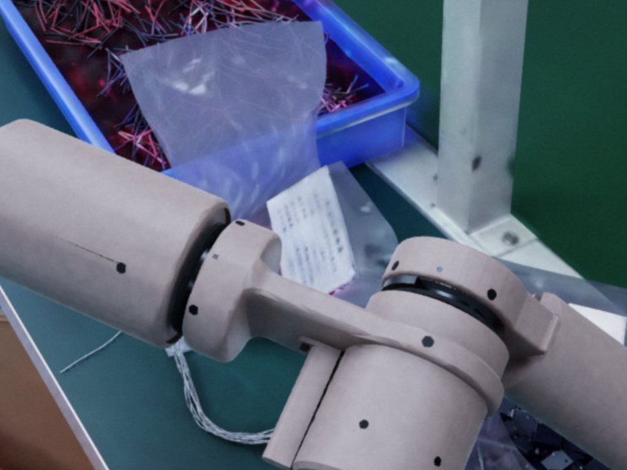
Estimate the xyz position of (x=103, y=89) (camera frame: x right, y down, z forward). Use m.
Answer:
(-0.169, -0.117, 0.936)

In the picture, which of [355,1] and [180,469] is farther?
[355,1]

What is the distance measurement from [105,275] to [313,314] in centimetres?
8.1

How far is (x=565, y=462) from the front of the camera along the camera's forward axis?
651 millimetres

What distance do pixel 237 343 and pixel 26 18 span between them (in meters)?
0.64

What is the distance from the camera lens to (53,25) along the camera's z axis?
1.00 metres

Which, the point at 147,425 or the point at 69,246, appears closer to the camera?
the point at 69,246

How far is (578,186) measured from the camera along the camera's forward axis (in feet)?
2.91

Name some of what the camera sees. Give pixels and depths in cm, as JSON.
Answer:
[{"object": "dark block", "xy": [539, 436], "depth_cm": 66.1}]

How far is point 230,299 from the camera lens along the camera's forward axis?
441mm

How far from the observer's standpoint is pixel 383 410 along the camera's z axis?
419 millimetres

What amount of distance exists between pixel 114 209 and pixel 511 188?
0.45m

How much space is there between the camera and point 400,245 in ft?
1.53

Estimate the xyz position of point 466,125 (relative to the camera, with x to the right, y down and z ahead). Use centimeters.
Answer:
(10.4, -7.4, 79.1)

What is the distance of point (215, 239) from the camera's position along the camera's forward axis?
18.27 inches

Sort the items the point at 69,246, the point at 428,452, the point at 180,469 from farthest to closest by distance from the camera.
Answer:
the point at 180,469 → the point at 69,246 → the point at 428,452

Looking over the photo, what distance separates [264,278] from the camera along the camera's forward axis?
0.45m

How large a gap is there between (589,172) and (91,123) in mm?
381
